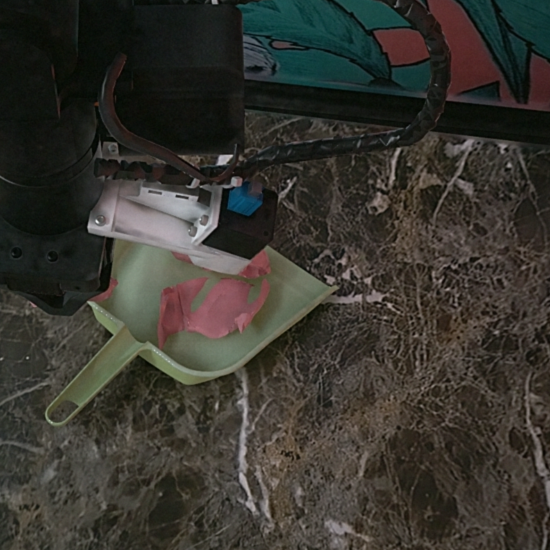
Has the spot at pixel <512, 171> got more than 100 inches of space between it and the camera? Answer yes or no.
Answer: No
How much is the distance from the pink paper scrap @ <227, 301> to the spot at pixel <62, 337>? No need to be exact.
Answer: 4 inches or so.
Could you check if the pink paper scrap @ <227, 301> is closer to the camera than 18 inches? Answer yes or no.
Answer: No
Give me the depth of the spot at pixel <155, 286>. No need to be exact.
Answer: 40 inches or so.
How far is the spot at pixel <382, 176> from the spot at pixel <2, 396>? No need to be exact.
Answer: About 11 inches, straight-line.
Can you tell how far the spot at pixel <2, 396> is from the camera? No need to be exact.
Answer: About 39 inches from the camera.
Quick one: depth of the spot at pixel <62, 337>? No need to be exact.
Answer: The spot at pixel <62, 337> sits about 39 inches away.
